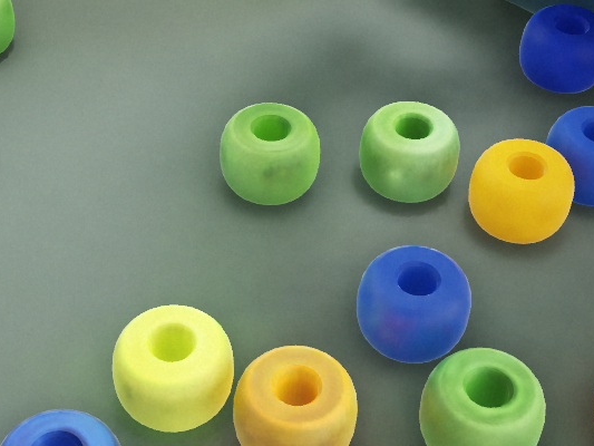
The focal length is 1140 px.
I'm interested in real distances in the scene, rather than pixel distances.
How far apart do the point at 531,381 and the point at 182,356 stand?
0.082 m

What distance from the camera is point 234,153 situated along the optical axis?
314 millimetres

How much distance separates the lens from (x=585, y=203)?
1.073 feet

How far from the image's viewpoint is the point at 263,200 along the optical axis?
320 millimetres

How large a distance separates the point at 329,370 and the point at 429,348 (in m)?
0.031

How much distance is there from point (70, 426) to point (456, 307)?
0.313 feet

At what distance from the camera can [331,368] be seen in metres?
0.260

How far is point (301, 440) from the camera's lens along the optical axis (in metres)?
0.249

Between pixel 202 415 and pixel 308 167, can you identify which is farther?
pixel 308 167

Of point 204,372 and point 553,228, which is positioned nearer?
point 204,372

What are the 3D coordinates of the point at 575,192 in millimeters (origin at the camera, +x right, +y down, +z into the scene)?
(79, -9, 324)

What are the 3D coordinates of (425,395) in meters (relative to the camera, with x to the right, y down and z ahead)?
(0.029, 0.039, 0.262)

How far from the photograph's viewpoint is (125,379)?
25.9cm

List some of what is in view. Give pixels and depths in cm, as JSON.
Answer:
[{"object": "blue bead", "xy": [395, 294], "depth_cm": 27.7}, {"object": "yellow-orange bead", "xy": [508, 194], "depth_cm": 30.6}, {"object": "green bead", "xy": [403, 132], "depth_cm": 33.0}, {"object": "yellow-green bead", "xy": [174, 389], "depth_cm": 25.6}]

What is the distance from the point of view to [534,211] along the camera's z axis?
0.306 m

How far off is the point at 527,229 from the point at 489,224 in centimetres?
1.1

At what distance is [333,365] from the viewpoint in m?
0.261
